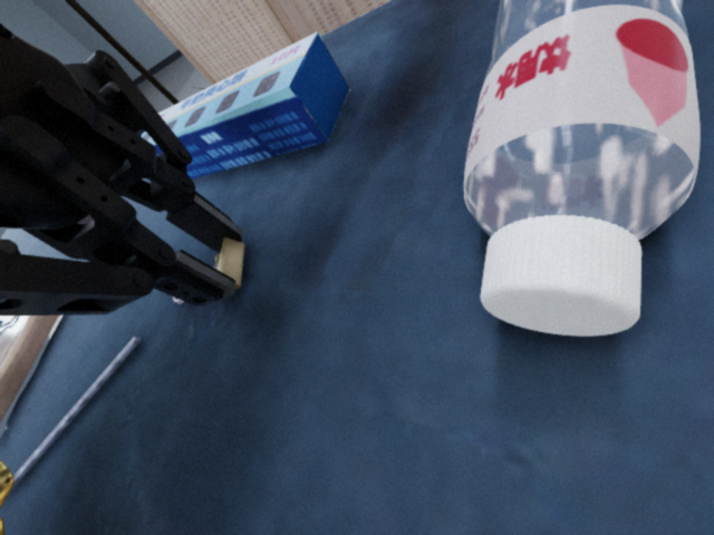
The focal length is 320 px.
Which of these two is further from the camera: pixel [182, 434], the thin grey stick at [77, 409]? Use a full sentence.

Of pixel [182, 434] and the thin grey stick at [77, 409], the more remote from the camera is the thin grey stick at [77, 409].

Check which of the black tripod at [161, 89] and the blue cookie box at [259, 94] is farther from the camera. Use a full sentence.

Between the black tripod at [161, 89] and the blue cookie box at [259, 94], the more distant from the lens is the black tripod.

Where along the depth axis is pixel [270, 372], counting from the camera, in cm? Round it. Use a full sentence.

From the lens, pixel [270, 372] is about 15 centimeters away.

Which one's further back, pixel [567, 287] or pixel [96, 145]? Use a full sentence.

Checking pixel [567, 287] against pixel [96, 145], the farther from the camera turns out to be pixel [96, 145].

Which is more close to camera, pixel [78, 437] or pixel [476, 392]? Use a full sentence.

Between pixel [78, 437] and pixel [476, 392], the lens is nearest to pixel [476, 392].

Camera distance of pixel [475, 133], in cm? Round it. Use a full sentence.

Seen from the camera, pixel [475, 133] lies at a depth of 9 centimeters.

